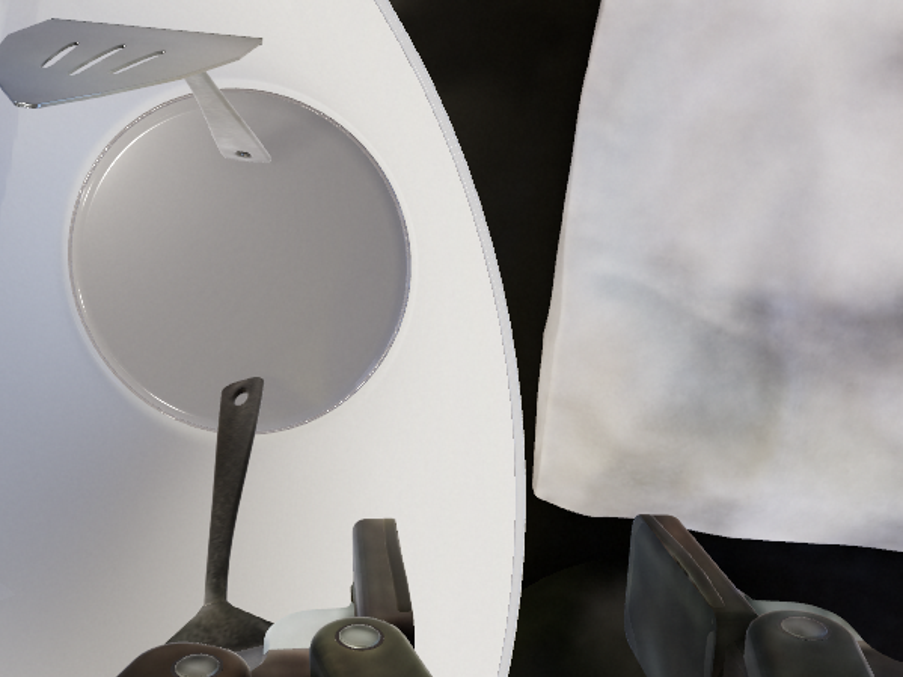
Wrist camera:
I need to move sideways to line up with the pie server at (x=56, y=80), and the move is 8 cm to the left.
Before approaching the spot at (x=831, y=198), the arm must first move 17 cm to the right and 3 cm up.
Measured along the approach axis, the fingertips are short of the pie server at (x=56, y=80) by 7 cm.
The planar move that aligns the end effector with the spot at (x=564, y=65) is 7 cm to the right and 8 cm up.
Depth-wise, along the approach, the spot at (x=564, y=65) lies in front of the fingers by 31 cm.
